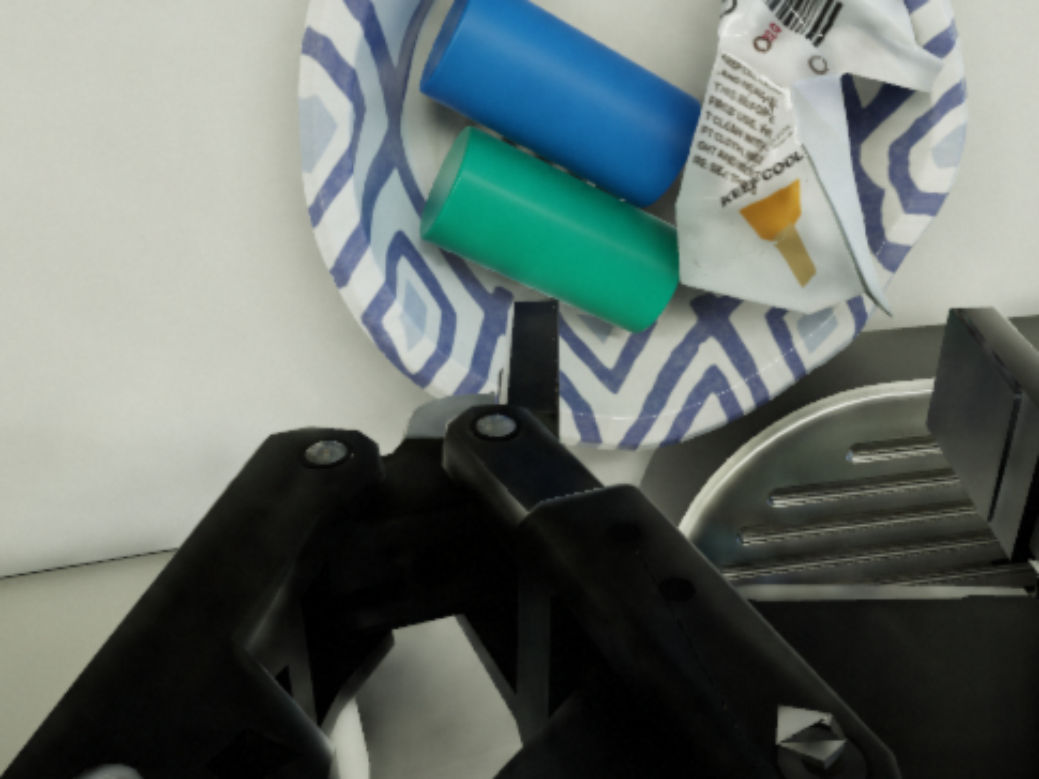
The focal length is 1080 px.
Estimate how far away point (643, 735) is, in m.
0.087
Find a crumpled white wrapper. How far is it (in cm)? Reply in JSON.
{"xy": [778, 163], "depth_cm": 23.2}
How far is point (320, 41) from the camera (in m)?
0.222
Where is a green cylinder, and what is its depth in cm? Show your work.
Pixel: (564, 260)
Opposite edges: (437, 177), (672, 293)
Size in the image = √((672 - 437)² + (293 - 177)²) = 262 px
Real size ≈ 6.3 cm
Depth = focal length × real size / size in the image = 1080 × 6.3 / 262 = 26.0 cm
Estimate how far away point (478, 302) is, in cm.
27.6
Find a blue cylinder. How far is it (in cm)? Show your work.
Pixel: (624, 146)
Opposite edges: (532, 151), (593, 37)
Size in the image = √((593 - 532)² + (151 - 37)²) = 129 px
Real size ≈ 2.9 cm
Depth = focal length × real size / size in the image = 1080 × 2.9 / 129 = 24.3 cm
